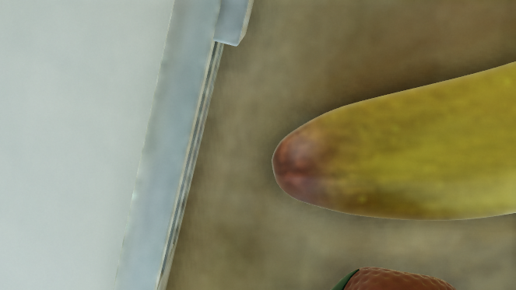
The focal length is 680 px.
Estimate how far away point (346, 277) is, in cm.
16.6
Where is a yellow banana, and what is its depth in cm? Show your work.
Pixel: (345, 169)
Edge pixels: (391, 93), (407, 219)
Apparent size = sqrt((407 - 391)^2 + (219 - 93)^2) = 127 px
True size ≈ 3.0 cm
Depth = focal length * true size / apparent size = 680 * 3.0 / 127 = 16.1 cm
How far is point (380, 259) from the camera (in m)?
0.192
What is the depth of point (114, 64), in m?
0.186
